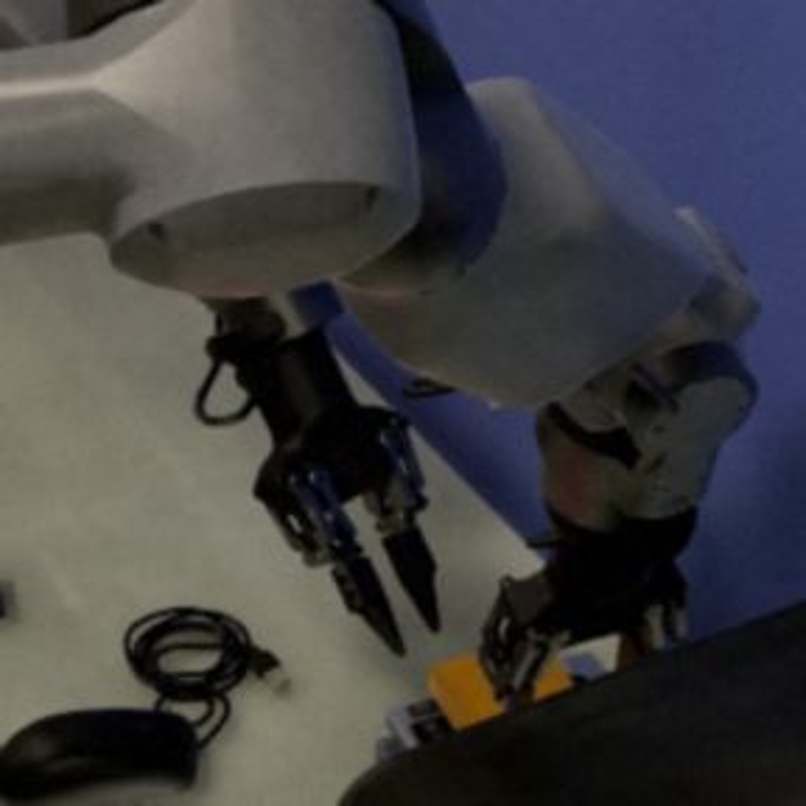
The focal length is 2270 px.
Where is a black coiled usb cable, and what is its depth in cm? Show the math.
Position in the image: (264, 670)
Endpoints: (156, 693), (246, 628)
Size in the image = √((246 − 156)² + (693 − 628)²) = 111 px
Actual size ≈ 6.9 cm
Depth = focal length × actual size ÷ size in the image = 2270 × 6.9 ÷ 111 = 141.1 cm
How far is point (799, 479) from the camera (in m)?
1.178
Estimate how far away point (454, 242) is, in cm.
71.4
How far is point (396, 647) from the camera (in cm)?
124.1
